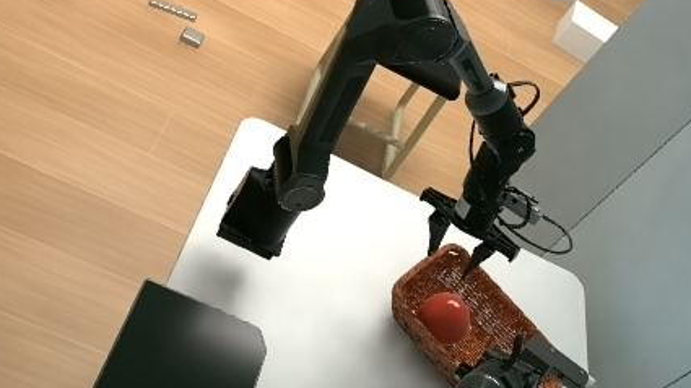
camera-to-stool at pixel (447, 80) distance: 7 feet.
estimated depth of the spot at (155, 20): 8 feet.
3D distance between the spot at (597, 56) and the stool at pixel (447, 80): 2 feet.
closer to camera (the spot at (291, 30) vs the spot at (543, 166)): The spot at (543, 166).
